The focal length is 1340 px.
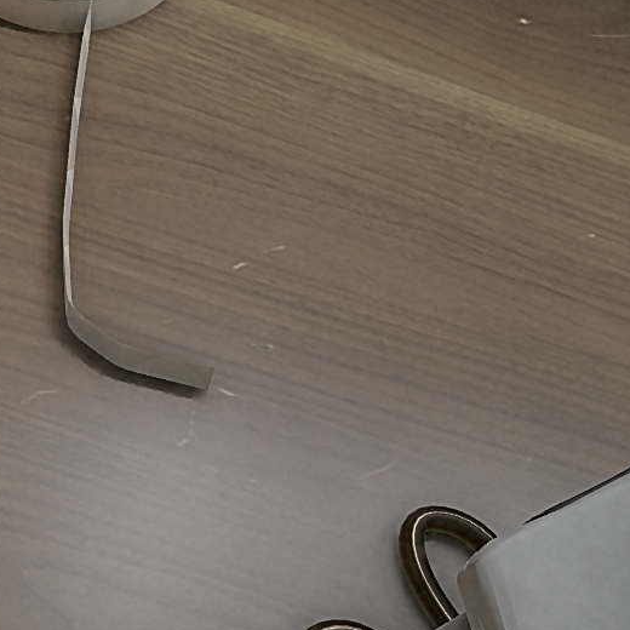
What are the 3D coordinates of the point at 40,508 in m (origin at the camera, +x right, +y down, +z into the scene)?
(-0.099, 0.070, 0.476)

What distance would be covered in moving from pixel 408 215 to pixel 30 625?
0.728 feet

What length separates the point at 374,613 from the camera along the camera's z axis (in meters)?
0.48

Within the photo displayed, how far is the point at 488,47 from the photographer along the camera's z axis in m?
0.59

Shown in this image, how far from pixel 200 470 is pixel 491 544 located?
27.2 centimetres

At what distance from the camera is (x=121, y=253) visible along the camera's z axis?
0.52 m

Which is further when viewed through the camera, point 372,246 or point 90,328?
point 372,246

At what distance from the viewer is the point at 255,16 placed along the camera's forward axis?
575mm

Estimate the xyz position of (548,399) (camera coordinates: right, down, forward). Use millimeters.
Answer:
(90, 33, 528)

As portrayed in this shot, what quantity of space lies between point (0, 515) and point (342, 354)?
14.4 centimetres

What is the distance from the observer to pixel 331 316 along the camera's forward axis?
526mm

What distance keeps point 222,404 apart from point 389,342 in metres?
0.07

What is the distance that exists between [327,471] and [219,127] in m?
0.15

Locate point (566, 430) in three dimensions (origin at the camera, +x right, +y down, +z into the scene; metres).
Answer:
(0.097, 0.045, 0.524)

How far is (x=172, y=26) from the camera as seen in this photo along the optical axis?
1.857 feet

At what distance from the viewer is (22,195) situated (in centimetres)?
52.3

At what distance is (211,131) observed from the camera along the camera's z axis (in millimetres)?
549

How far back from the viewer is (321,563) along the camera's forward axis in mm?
486

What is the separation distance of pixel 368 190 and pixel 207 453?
5.20 inches
